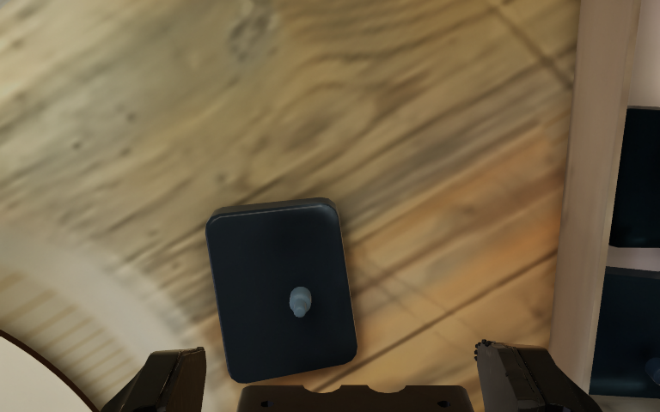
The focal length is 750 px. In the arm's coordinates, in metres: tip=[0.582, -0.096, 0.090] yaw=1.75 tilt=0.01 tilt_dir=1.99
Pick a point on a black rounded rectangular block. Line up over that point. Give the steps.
Black rounded rectangular block: pixel (267, 293)
Spot straight below the gripper: (338, 275)
Error right in the picture ≈ -0.024 m
Error up in the picture ≈ -0.006 m
Picture right, in the arm's axes = (cos(yaw), sin(yaw)) = (cos(1.75), sin(1.75)) = (-0.178, 0.984)
Picture up, in the arm's axes = (-sin(yaw), cos(yaw)) = (-0.984, -0.178)
Move = error right · picture right + error up · picture up = -0.024 · (-0.178, 0.984) + (-0.006) · (-0.984, -0.178) = (0.010, -0.023) m
Target = tip + move = (0.582, -0.096) + (0.010, -0.023) = (0.592, -0.119) m
Distance to move = √(0.010² + (-0.023)²) = 0.025 m
Lined up before moving (within 0.02 m)? 0.025 ≥ 0.02, so no
